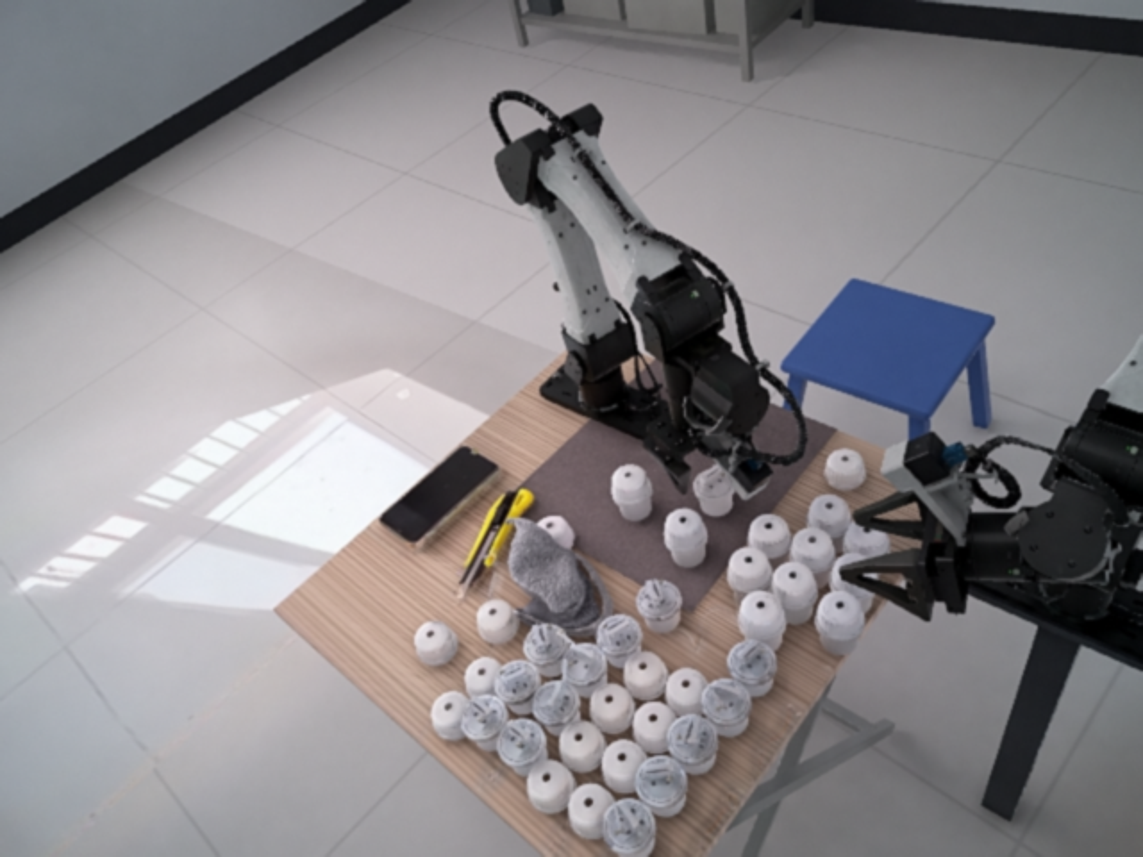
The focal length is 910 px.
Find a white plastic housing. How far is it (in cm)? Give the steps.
Pixel: (588, 827)
Edges: (580, 835), (598, 785)
Apparent size = √((598 - 580)² + (835 - 785)²) = 53 px
Physical size ≈ 4.9 cm
Depth = focal length · physical size / apparent size = 910 · 4.9 / 53 = 84.1 cm
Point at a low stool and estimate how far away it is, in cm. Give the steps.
Pixel: (918, 332)
Edges: (802, 337), (989, 388)
Apparent size = √((989 - 802)² + (388 - 337)²) = 194 px
Physical size ≈ 37.8 cm
Depth = focal length · physical size / apparent size = 910 · 37.8 / 194 = 177.3 cm
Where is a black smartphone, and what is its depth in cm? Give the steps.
Pixel: (468, 475)
Edges: (395, 535), (483, 456)
Apparent size = √((483 - 395)² + (535 - 456)²) = 118 px
Physical size ≈ 16.1 cm
Depth = focal length · physical size / apparent size = 910 · 16.1 / 118 = 124.2 cm
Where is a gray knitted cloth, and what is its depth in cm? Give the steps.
Pixel: (567, 586)
Edges: (521, 620), (571, 550)
Apparent size = √((571 - 521)² + (620 - 550)²) = 86 px
Physical size ≈ 10.4 cm
Depth = focal length · physical size / apparent size = 910 · 10.4 / 86 = 110.0 cm
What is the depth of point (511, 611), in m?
1.043
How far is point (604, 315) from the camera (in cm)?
113.3
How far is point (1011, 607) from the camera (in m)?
0.954
